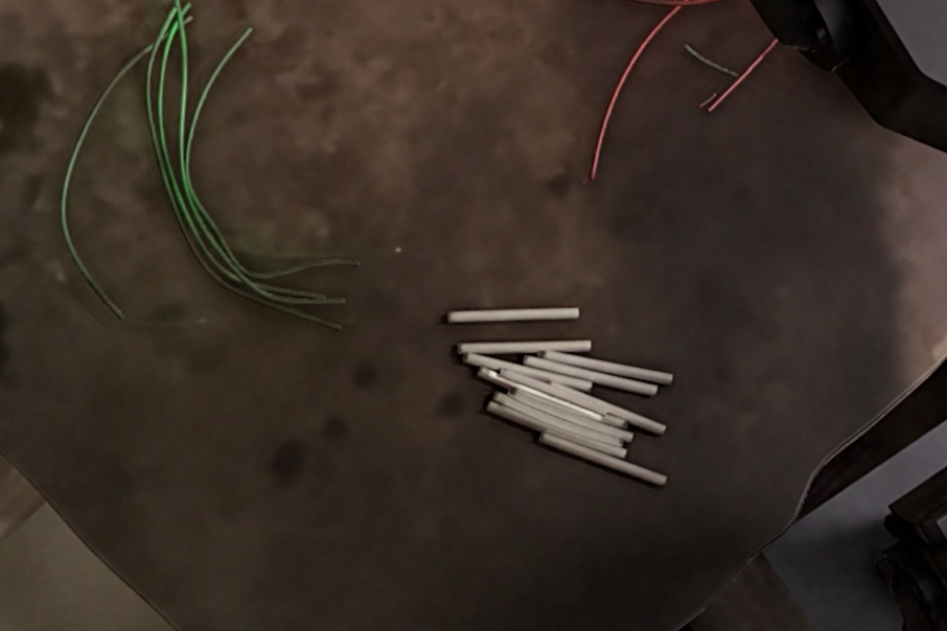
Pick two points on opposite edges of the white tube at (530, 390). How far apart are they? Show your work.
True size ≈ 7.8 cm
Endpoints: (477, 371), (627, 427)
Size in pixels = √((627 − 477)² + (427 − 371)²) = 160 px
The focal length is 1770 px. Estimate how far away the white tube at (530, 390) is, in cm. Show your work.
Depth = focal length × true size ÷ size in pixels = 1770 × 7.8 ÷ 160 = 86.3 cm
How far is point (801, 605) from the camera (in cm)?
84.8
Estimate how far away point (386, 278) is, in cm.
88.7
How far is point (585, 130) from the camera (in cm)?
88.7
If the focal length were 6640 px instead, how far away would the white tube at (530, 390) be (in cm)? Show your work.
Depth = focal length × true size ÷ size in pixels = 6640 × 7.8 ÷ 160 = 323.7 cm
